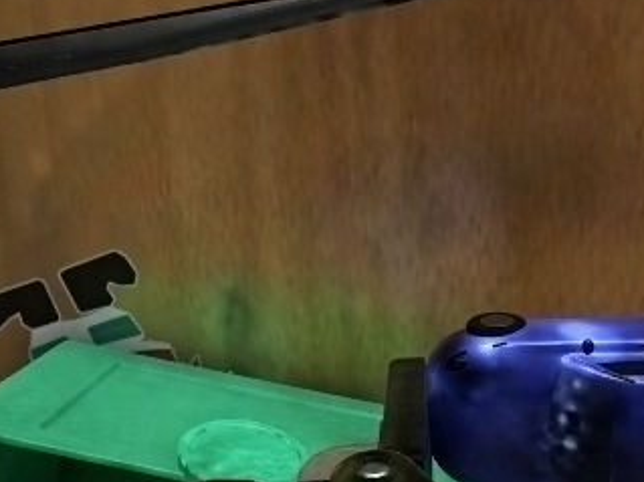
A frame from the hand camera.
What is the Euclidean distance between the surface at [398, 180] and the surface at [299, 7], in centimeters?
Best guess: 19.9 centimeters.
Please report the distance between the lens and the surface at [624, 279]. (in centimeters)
The surface at [624, 279] sits about 23.4 centimeters away.
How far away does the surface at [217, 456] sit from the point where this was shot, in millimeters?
Roughly 205 millimeters from the viewpoint.
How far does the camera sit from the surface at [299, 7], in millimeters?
Roughly 39 millimeters from the viewpoint.
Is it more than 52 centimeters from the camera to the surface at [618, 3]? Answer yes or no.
No
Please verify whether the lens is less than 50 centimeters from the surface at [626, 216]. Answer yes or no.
Yes
